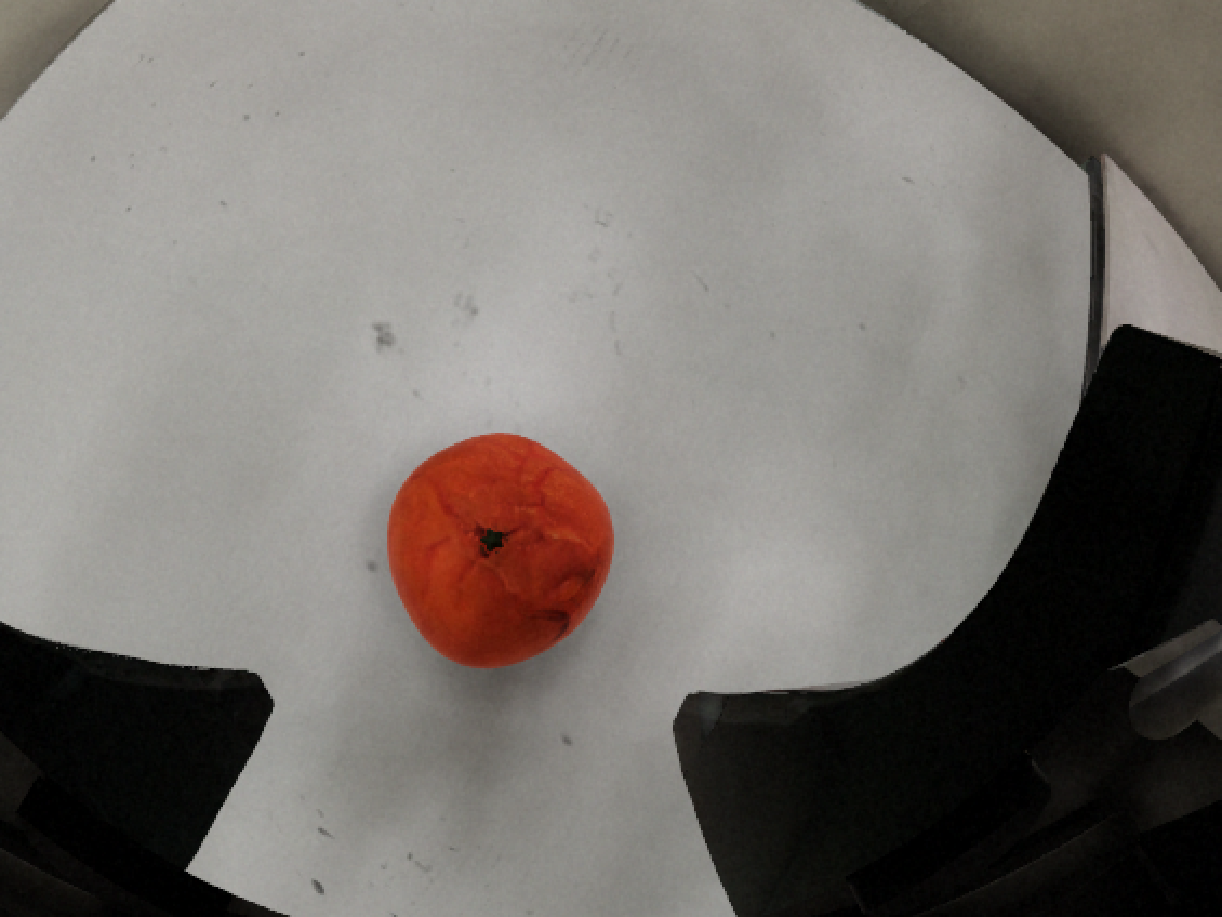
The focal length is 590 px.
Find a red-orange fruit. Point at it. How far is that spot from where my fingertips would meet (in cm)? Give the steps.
Where the fingertips would meet: at (462, 684), depth ≈ 11.5 cm
Red-orange fruit: at (472, 572), depth ≈ 13.6 cm
Forward = object depth − fingertip depth = 13.6 − 11.5 = 2.1 cm
Right of the fingertips ≈ 0.1 cm
Down from the fingertips ≈ -2.0 cm
Total distance = √(forward² + right² + down²) = √(2.1² + 0.1² + (-2.0)²) = 2.9 cm
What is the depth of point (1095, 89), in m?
0.224
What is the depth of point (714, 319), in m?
0.225
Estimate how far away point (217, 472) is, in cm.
21.1
